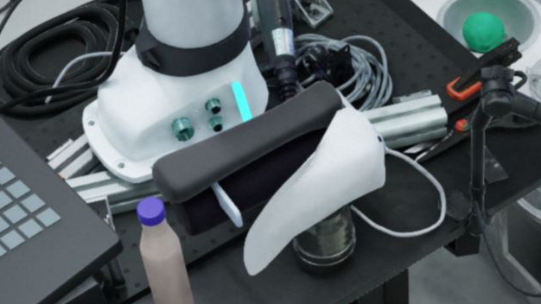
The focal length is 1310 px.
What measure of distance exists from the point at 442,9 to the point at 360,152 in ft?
2.601

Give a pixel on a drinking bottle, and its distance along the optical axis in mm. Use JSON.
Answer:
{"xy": [156, 234], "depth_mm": 1330}

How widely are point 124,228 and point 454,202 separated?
0.384 metres

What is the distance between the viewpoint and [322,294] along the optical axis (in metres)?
1.455

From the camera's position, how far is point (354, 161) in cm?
136.6

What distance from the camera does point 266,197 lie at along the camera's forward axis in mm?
1427

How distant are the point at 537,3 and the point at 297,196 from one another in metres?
0.897

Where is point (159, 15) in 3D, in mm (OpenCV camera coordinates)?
(-120, -148, 1408)

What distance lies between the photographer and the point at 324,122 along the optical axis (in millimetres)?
1412

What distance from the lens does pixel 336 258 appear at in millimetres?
1447

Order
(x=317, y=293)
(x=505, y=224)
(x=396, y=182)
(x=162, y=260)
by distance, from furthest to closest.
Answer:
(x=505, y=224) > (x=396, y=182) > (x=317, y=293) > (x=162, y=260)

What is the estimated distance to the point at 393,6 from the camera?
1.751 m

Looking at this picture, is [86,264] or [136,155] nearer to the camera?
[86,264]

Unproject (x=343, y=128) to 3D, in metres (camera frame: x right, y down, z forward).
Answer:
(0.077, -0.025, 1.381)

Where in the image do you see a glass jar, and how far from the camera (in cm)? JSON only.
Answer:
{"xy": [328, 250], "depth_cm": 143.6}

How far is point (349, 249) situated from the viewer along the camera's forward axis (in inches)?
57.22

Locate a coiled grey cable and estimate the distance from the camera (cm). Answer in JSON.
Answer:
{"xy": [361, 75], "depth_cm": 163.4}

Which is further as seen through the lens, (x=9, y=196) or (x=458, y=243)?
(x=458, y=243)

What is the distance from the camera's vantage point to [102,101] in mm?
1509

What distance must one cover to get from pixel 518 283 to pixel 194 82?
0.923 m
